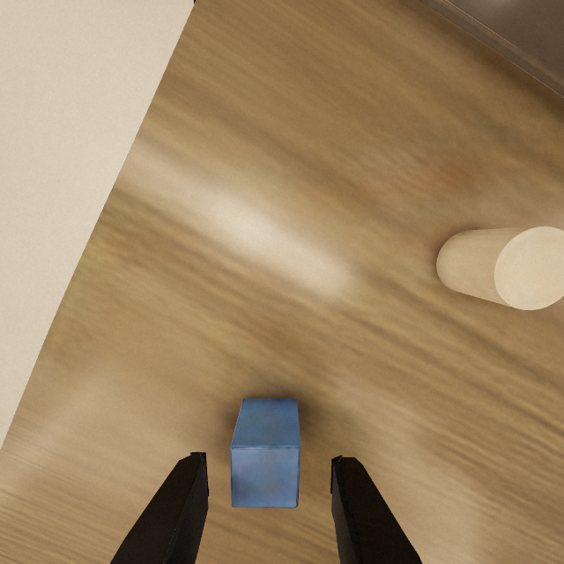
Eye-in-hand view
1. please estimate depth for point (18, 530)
135 mm
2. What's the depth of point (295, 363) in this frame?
117 mm
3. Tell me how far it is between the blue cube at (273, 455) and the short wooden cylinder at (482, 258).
108 mm
